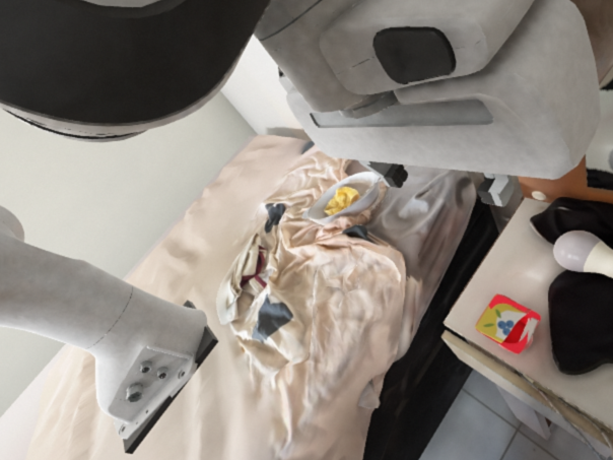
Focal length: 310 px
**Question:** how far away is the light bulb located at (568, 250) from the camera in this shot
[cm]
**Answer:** About 40 cm.

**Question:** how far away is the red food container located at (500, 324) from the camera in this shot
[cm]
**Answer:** About 41 cm.

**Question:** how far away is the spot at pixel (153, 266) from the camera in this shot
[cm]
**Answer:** About 143 cm.

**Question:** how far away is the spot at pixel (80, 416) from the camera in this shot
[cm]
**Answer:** About 106 cm.

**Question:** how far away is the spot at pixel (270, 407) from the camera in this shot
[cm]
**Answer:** About 59 cm.

